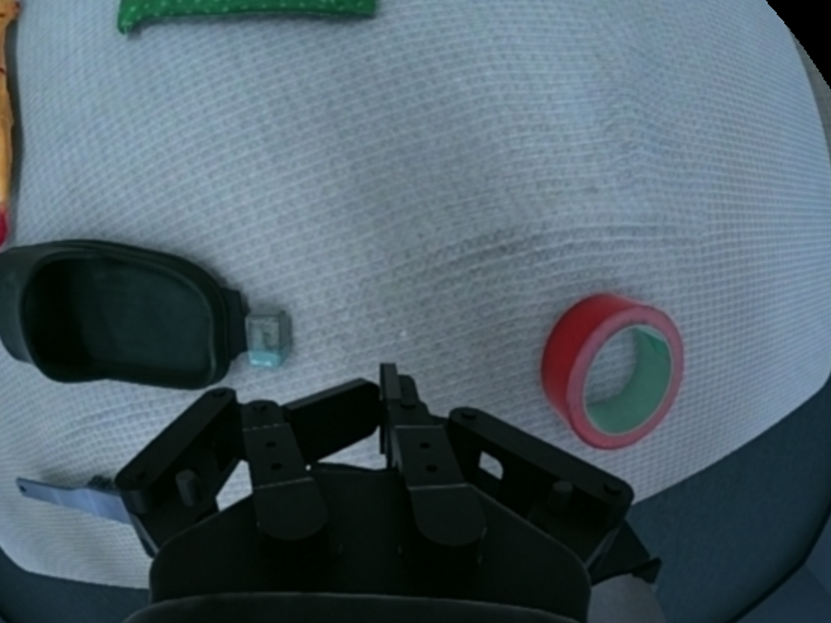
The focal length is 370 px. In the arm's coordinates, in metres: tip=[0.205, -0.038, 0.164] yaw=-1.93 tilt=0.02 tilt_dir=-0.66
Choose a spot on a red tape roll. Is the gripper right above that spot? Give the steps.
Red tape roll: at (599, 313)
Where the gripper would land: (379, 329)
Error right in the picture ≈ 0.141 m
Error up in the picture ≈ 0.023 m
Picture right, in the arm's axes = (cos(yaw), sin(yaw)) = (cos(-1.93), sin(-1.93)) = (-0.352, -0.936)
Picture up, in the arm's axes = (-sin(yaw), cos(yaw)) = (0.936, -0.352)
Move = error right · picture right + error up · picture up = 0.141 · (-0.352, -0.936) + 0.023 · (0.936, -0.352) = (-0.028, -0.140) m
Goal = tip + move = (0.205, -0.038) + (-0.028, -0.140) = (0.177, -0.178) m
Distance to move = √((-0.028)² + (-0.140)²) = 0.143 m
Lined up (within 0.02 m)? 0.143 ≥ 0.02, so no
